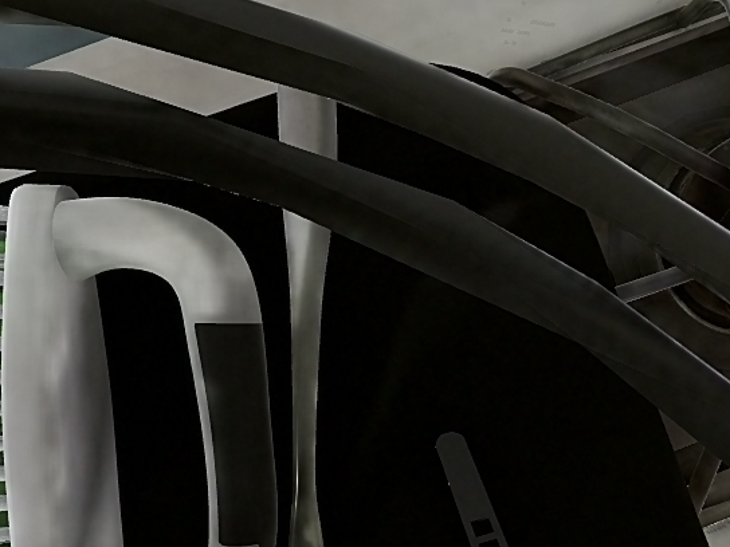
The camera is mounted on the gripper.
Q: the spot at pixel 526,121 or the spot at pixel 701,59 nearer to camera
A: The spot at pixel 526,121 is nearer.
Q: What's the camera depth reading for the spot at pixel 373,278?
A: Estimated at 12.9 cm.
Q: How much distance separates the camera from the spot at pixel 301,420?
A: Depth: 11.7 cm.
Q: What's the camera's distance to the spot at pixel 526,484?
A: Maybe 12.5 cm.
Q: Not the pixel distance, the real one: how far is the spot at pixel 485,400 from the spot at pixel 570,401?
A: It comes to 2.0 cm.
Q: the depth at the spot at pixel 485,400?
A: I'd say 12.7 cm.
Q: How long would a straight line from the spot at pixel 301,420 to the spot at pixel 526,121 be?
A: 9.1 cm or so.
